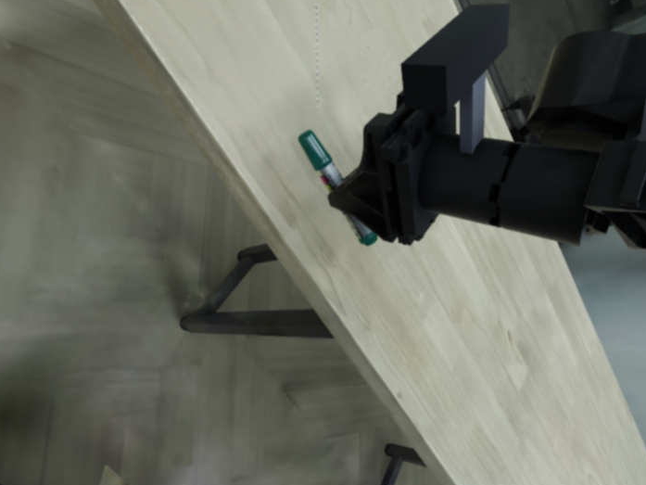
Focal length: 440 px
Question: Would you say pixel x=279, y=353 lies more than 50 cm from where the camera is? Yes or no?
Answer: Yes

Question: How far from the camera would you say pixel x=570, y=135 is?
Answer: About 26.8 cm

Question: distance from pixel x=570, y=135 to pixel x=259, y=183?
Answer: About 23.9 cm

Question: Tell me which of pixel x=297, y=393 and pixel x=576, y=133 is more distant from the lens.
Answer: Pixel x=297, y=393

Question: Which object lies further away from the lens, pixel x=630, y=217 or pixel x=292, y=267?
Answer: Pixel x=292, y=267

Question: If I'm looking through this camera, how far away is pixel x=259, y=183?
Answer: About 38.7 cm

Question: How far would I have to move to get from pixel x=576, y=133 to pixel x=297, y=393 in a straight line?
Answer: About 110.3 cm

